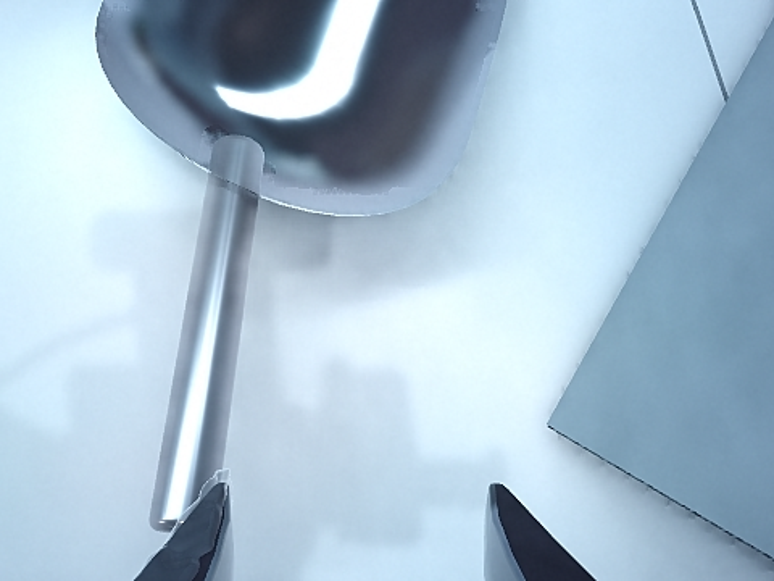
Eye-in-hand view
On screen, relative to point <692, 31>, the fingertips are lower.
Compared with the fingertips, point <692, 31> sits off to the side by 13 centimeters right.
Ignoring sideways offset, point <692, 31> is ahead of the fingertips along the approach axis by 18 centimeters.
